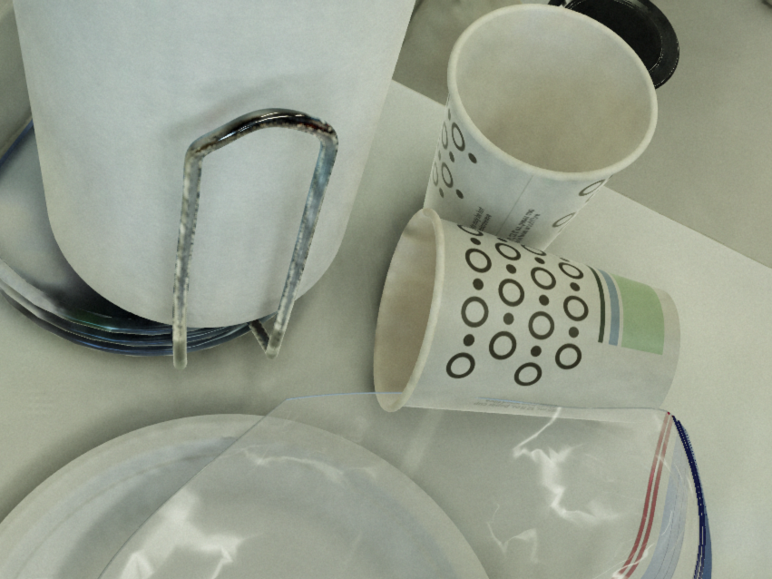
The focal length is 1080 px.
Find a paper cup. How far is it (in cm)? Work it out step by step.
Position in the image: (498, 156)
Opposite edges: (448, 95), (639, 156)
Span in the image = sqrt((639 - 448)**2 + (156 - 95)**2) = 201 px
True span ~ 8.1 cm
Depth = focal length * true span / span in the image = 1080 * 8.1 / 201 = 43.5 cm
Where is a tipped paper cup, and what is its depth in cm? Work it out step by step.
Position in the image: (573, 345)
Opposite edges: (379, 309), (676, 309)
Span in the image = 676 - 379 = 297 px
True span ~ 13.4 cm
Depth = focal length * true span / span in the image = 1080 * 13.4 / 297 = 48.7 cm
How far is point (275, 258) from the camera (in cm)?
41.4
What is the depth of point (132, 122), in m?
0.33
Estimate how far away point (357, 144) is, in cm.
38.2
